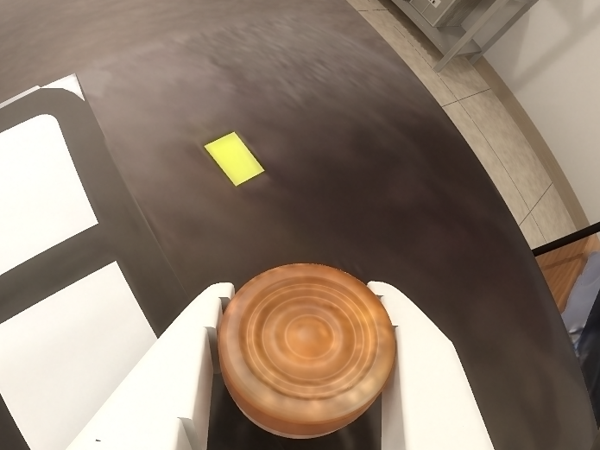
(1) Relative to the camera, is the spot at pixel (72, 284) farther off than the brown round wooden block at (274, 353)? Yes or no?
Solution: Yes.
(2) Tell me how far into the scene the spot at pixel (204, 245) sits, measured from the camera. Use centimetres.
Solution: 10.6 cm.
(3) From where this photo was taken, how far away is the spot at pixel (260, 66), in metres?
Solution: 0.142 m.
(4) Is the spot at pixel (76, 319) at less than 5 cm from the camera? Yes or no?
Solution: No.
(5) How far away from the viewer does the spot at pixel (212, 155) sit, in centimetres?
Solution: 11.8 cm.
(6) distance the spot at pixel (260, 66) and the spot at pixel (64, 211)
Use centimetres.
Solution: 9.5 cm.
